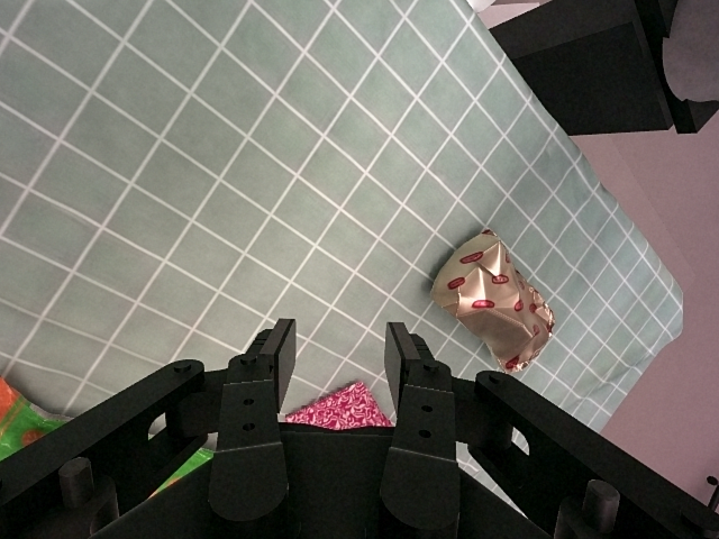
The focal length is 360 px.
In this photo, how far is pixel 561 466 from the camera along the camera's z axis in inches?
3.20

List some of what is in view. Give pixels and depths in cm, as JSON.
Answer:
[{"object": "gold foil bag", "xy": [481, 276], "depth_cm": 34.5}]

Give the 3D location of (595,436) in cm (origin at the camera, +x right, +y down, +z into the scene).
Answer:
(5.3, 3.8, 8.5)

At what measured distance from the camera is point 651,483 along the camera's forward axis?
0.073m

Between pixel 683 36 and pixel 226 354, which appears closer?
pixel 226 354

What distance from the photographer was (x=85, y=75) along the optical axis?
8.86 inches

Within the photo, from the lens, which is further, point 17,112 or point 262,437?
point 17,112

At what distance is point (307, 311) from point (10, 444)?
0.230 meters

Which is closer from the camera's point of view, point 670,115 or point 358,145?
point 358,145

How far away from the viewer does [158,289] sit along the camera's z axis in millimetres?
279

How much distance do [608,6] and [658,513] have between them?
0.563 m

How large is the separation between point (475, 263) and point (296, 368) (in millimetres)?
199

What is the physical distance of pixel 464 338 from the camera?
0.421 m

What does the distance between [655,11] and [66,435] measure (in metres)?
0.545

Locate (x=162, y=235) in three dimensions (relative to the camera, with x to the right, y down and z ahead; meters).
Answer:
(-0.152, -0.026, 0.269)

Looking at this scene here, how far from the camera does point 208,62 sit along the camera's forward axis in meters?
0.250

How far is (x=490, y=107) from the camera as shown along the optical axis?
1.144 ft

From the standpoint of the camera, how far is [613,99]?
1.536ft
